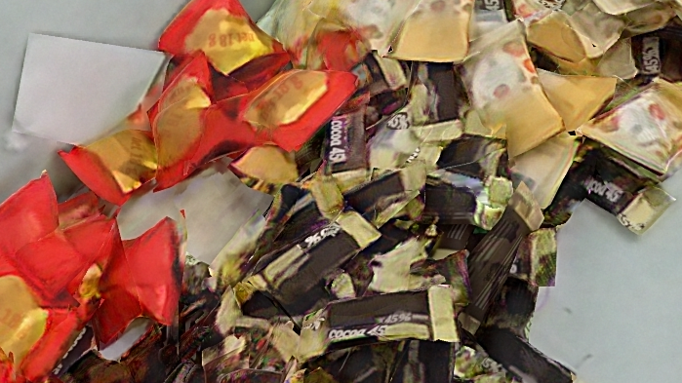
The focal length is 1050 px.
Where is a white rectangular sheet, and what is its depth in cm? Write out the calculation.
Pixel: (91, 78)
Edge pixels: (84, 147), (99, 42)
Apparent size = √((99 − 84)² + (147 − 42)²) = 106 px
Actual size ≈ 6.4 cm
Depth = focal length × actual size / apparent size = 1050 × 6.4 / 106 = 63.4 cm
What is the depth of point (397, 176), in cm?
49.7
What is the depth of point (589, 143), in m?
0.50
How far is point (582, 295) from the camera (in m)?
0.47
